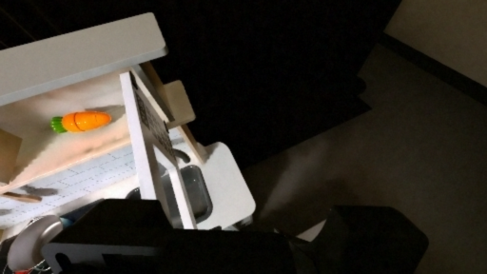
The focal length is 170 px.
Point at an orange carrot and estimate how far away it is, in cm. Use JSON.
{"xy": [86, 123], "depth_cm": 30.6}
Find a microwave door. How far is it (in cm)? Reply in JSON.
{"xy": [143, 126], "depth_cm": 18.4}
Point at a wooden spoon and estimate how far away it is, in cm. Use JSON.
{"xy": [26, 200], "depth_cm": 42.3}
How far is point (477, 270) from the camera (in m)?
0.798
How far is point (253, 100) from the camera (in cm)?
144.9
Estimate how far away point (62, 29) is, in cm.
74.6
